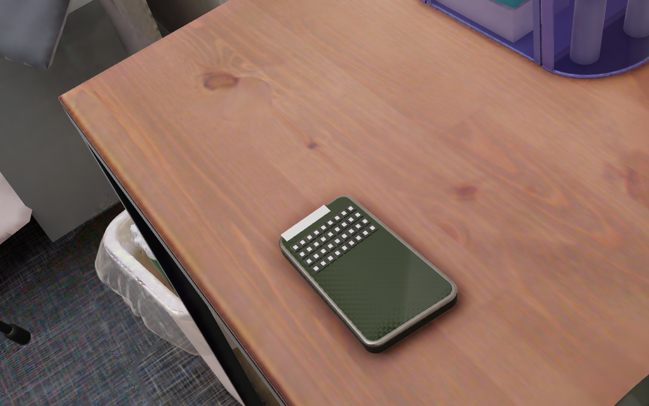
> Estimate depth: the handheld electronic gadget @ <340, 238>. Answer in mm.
About 464 mm.
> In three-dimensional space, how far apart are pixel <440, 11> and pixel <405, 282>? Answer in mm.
About 264 mm.
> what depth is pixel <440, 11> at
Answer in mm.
About 609 mm.
